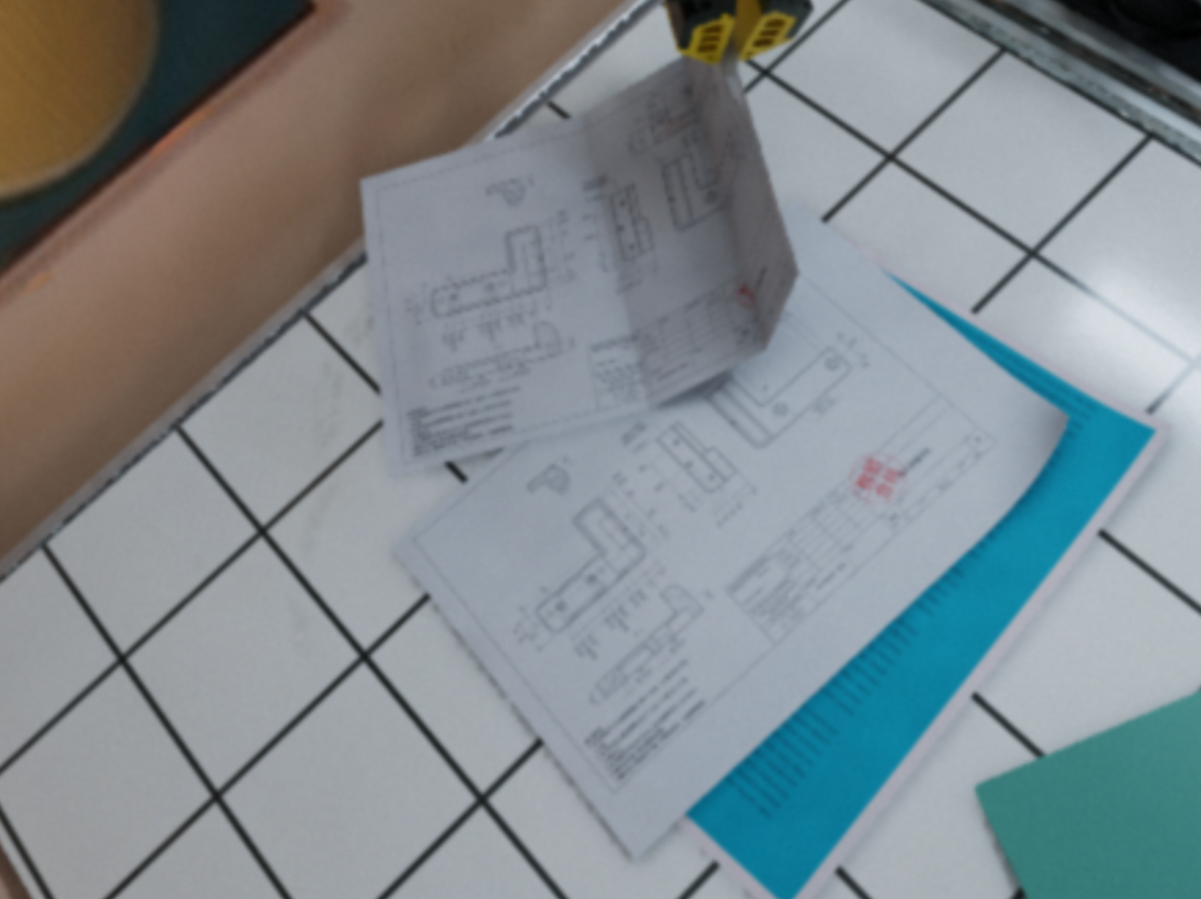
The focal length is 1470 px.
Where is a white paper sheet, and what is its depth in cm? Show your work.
Position in the image: (853, 419)
Edge pixels: (514, 702), (950, 325)
Span in the image = √((950 - 514)² + (702 - 325)²) = 576 px
Real span ≈ 29.7 cm
Depth = focal length × real span / span in the image = 1470 × 29.7 / 576 = 75.8 cm
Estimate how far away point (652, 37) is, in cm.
93.5
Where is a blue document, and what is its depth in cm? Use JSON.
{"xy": [949, 639], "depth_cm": 69.6}
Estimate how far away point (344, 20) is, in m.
0.872
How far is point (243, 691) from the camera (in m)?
0.777
